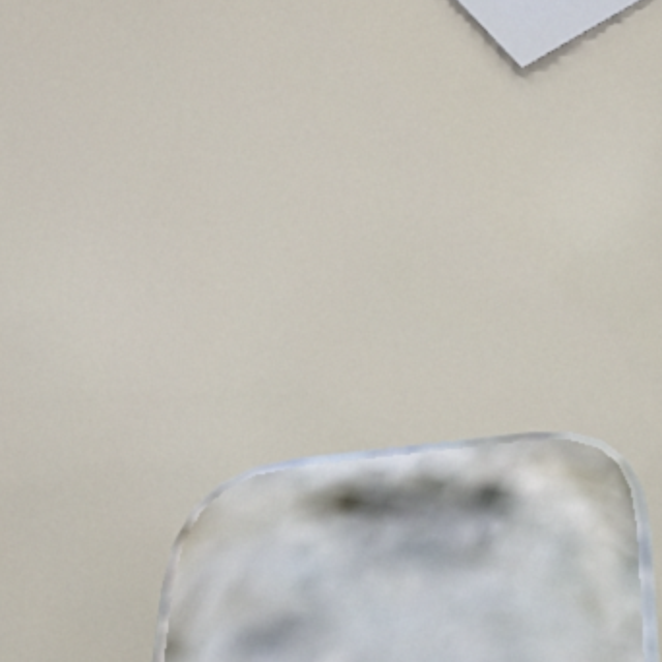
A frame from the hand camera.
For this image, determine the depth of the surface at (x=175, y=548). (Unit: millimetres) 99
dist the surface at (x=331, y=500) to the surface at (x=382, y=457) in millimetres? 7
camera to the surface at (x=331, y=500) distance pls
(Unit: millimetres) 99
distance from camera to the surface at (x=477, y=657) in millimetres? 88
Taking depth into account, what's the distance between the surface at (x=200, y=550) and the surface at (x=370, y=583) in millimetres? 18
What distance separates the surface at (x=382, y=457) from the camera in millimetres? 101
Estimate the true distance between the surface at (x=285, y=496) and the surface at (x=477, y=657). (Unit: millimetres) 26
